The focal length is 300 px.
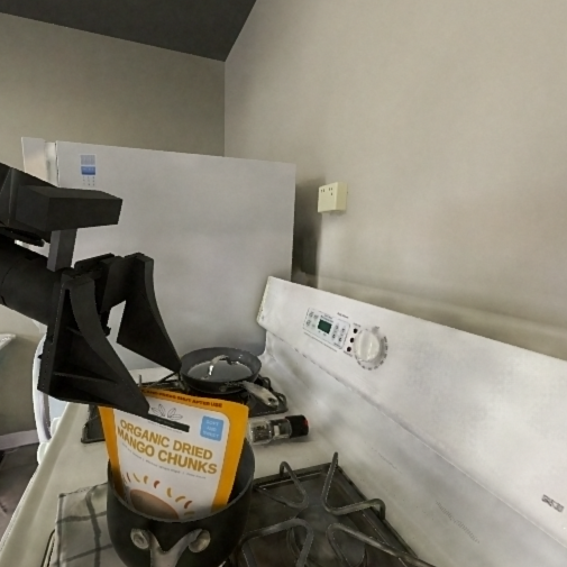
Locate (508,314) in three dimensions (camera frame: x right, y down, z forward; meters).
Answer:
(0.363, 0.055, 0.596)

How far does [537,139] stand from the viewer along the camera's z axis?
557 millimetres

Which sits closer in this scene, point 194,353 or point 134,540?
point 134,540

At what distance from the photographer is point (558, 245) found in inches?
21.16

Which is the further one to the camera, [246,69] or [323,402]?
[246,69]

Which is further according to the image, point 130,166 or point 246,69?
point 246,69

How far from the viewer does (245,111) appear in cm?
164.9

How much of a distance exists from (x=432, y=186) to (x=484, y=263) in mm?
193

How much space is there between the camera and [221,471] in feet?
0.855

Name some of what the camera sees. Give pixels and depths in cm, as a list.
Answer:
- dark frying pan [212, 387]: 62.3 cm
- pepper grinder [270, 431]: 56.2 cm
- black saucepan [170, 539]: 25.1 cm

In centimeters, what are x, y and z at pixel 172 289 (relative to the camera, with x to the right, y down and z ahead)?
(-34.4, 1.7, 84.1)

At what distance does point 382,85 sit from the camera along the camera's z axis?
0.820 metres

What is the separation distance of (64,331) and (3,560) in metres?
0.347

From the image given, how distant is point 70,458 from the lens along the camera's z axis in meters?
0.457

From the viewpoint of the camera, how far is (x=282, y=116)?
128.0 cm

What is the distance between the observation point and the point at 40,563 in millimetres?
304

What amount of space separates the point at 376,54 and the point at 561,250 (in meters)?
0.636

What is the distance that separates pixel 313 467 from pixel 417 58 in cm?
85.9
